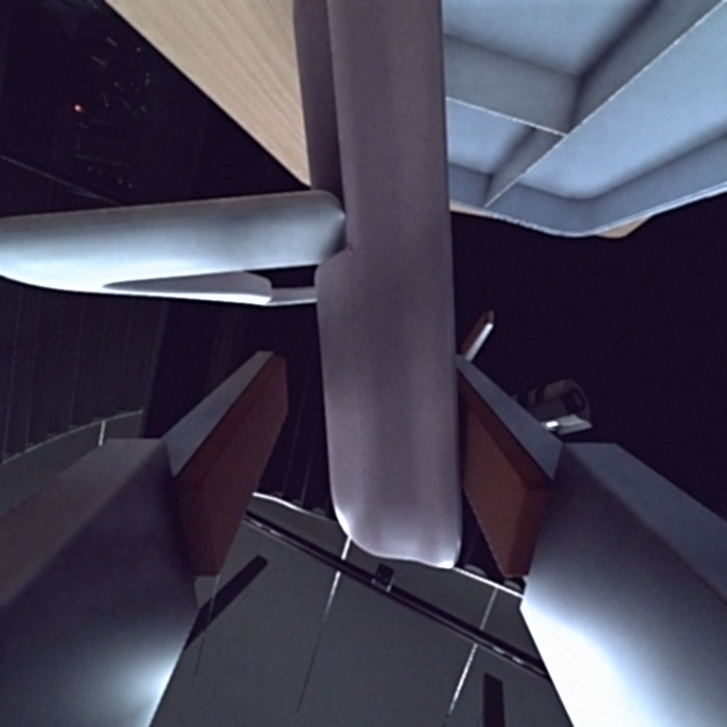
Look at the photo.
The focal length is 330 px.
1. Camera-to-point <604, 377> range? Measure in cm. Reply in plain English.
From the lens, point <604, 377> is about 156.1cm away.
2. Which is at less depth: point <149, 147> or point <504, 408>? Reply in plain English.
From the camera's viewpoint, the closer of point <149, 147> and point <504, 408> is point <504, 408>.
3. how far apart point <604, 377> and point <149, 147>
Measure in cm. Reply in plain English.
The distance from point <604, 377> to point <149, 147> is 216.6cm.
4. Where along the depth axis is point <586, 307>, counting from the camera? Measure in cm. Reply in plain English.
Point <586, 307> appears at a camera distance of 151.3cm.
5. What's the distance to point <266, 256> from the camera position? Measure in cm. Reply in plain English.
Relative to the camera, point <266, 256> sits at a depth of 6.4cm.
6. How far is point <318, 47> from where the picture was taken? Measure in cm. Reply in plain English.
Point <318, 47> is at a depth of 6.7cm.
